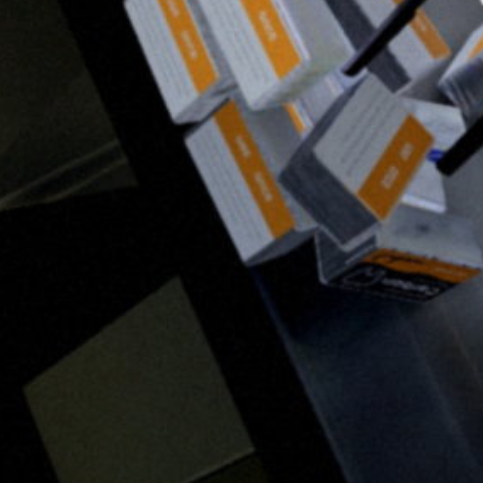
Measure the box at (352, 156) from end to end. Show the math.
Physical size ≈ 6.5 cm
Edges: (318, 121), (399, 203)
Apparent size = √((399 − 318)² + (203 − 121)²) = 115 px
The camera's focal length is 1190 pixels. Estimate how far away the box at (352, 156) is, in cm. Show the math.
Distance = focal length × physical size ÷ apparent size = 1190 × 6.5 ÷ 115 = 67.3 cm
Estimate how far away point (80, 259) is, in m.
1.091
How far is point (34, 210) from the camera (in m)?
1.087
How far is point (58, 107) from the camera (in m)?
0.899
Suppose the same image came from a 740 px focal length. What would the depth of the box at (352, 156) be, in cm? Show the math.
Distance = focal length × physical size ÷ apparent size = 740 × 6.5 ÷ 115 = 41.8 cm
